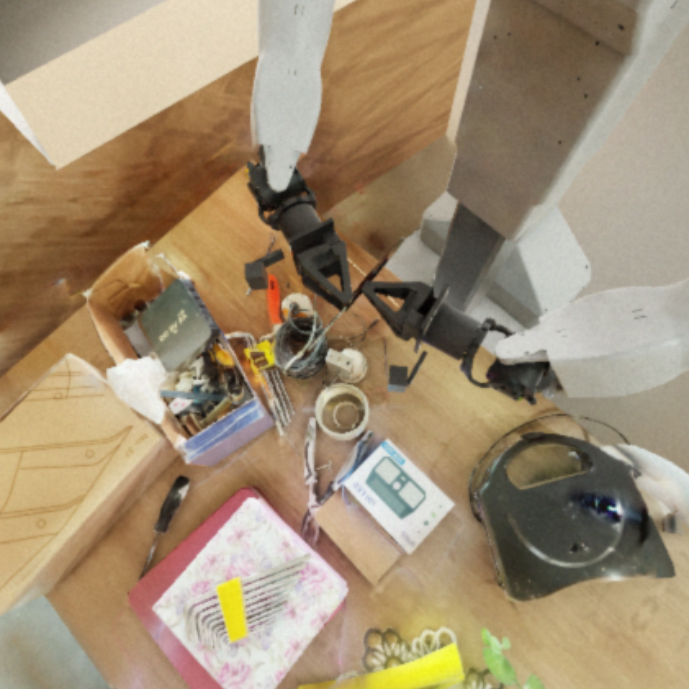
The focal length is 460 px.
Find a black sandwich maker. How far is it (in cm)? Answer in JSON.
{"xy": [609, 519], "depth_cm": 66.2}
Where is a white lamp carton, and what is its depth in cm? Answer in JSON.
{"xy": [400, 501], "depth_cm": 69.6}
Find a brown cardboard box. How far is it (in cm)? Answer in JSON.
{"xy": [74, 465], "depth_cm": 66.3}
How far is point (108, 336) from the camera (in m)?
0.775
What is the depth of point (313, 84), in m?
0.626
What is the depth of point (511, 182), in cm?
73.4
